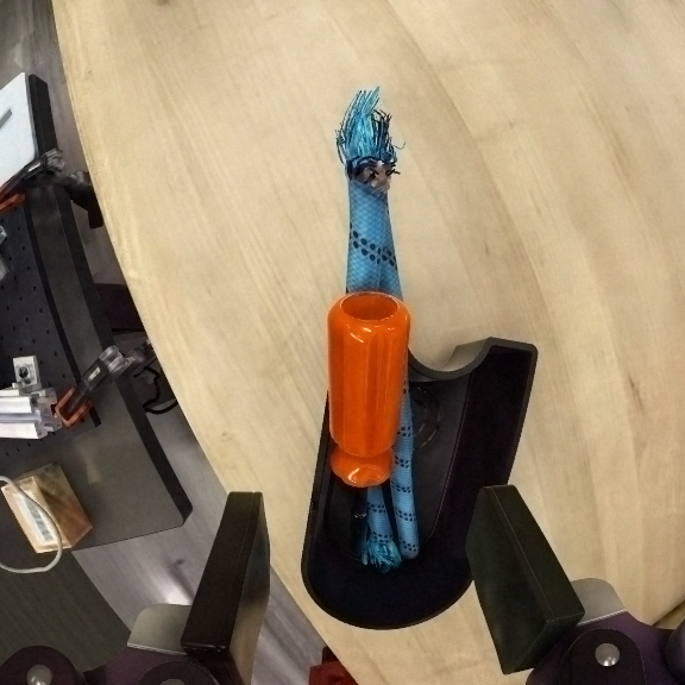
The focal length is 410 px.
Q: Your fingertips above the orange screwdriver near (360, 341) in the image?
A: No.
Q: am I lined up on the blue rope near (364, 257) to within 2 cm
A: No.
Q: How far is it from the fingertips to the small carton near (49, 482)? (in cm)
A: 44.5 cm.
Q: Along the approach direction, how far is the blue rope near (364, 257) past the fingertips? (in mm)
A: 79 mm.
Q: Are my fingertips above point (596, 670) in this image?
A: Yes.
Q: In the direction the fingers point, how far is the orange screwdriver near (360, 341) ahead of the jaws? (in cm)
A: 5.6 cm.
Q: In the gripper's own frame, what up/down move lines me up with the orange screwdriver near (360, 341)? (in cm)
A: Up by 2.2 cm.
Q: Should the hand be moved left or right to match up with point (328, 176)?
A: Left.
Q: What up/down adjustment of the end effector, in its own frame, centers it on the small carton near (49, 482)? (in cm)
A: Down by 20.3 cm.
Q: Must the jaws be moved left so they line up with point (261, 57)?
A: Yes.
